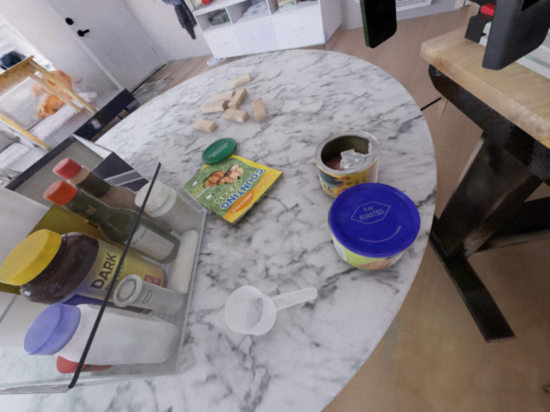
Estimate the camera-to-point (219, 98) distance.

62.7 cm.

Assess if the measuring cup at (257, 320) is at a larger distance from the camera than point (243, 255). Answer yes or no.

No.

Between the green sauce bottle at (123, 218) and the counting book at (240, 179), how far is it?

19.7 cm.

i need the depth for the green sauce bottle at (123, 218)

27.8 cm.

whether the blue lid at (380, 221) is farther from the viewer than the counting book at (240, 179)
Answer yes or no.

No.

